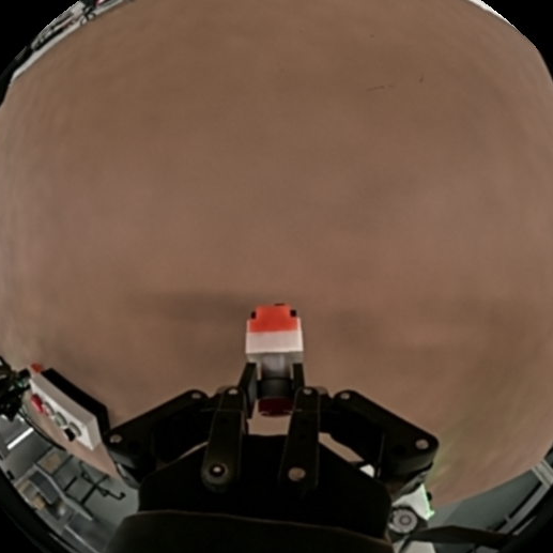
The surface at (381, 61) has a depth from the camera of 0.215 m.
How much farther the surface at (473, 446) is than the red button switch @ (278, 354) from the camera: 0.107 m.
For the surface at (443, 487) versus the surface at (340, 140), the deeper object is the surface at (443, 487).
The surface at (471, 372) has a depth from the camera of 0.251 m.
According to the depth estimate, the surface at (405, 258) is 0.247 m from the camera.
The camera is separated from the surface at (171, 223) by 0.267 m.
